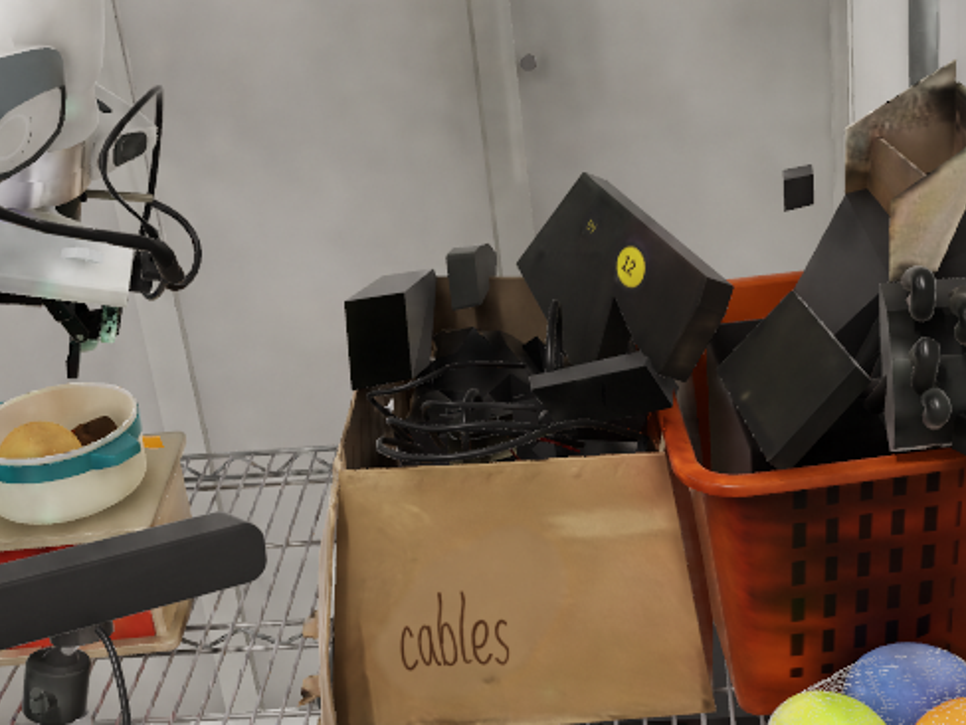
Width-wise, the black case located at (772, 371) comes in at 3.1 inches.
The distance from the black box located at (377, 327) to the flat black box located at (616, 280) is 6.8 inches.
In this image, the depth of the white pot is roughly 48.1 inches.
